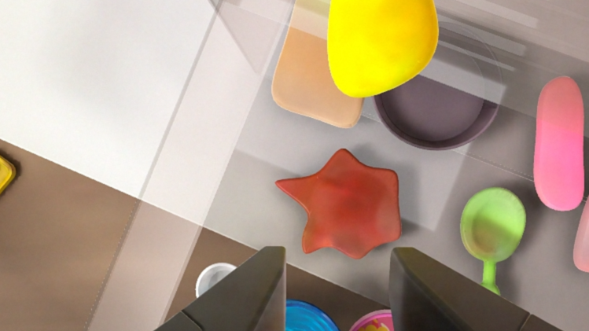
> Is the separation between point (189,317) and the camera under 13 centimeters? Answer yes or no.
yes
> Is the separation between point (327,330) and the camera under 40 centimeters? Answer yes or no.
yes
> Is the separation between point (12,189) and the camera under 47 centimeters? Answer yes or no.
no
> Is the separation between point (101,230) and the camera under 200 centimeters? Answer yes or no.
yes
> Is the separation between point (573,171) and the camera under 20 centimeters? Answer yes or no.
no
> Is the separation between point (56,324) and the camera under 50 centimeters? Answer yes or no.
no
